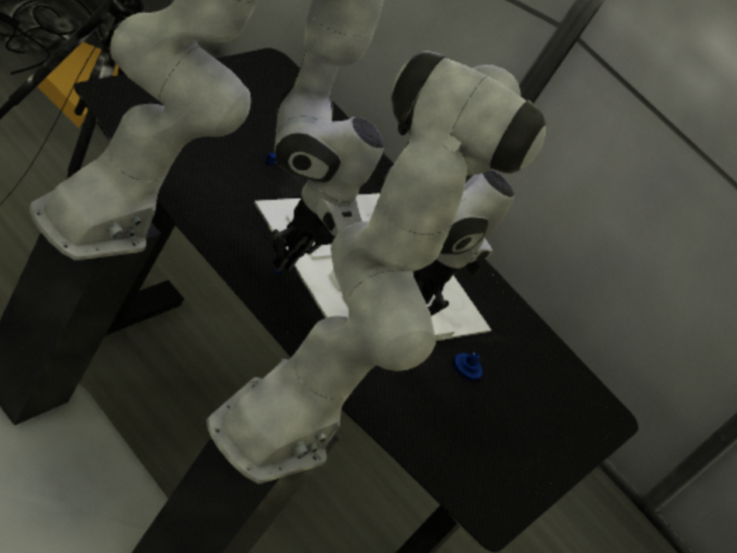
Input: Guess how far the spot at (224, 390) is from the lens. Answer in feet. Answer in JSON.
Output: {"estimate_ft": 10.3}
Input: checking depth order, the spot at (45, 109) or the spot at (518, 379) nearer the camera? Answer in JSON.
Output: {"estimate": "spot at (518, 379)"}
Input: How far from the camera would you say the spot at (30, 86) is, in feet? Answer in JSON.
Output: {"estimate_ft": 8.7}
